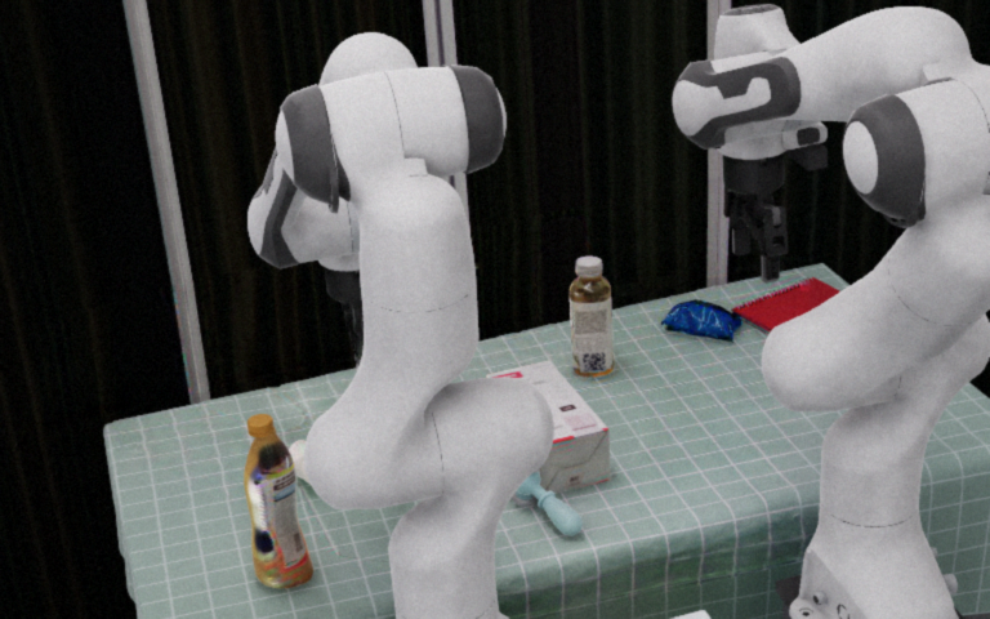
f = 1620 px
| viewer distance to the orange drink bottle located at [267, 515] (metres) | 1.97 |
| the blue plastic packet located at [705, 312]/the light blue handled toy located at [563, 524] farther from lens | blue plastic packet |
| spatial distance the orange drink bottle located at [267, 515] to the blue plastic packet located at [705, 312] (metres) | 0.87 |
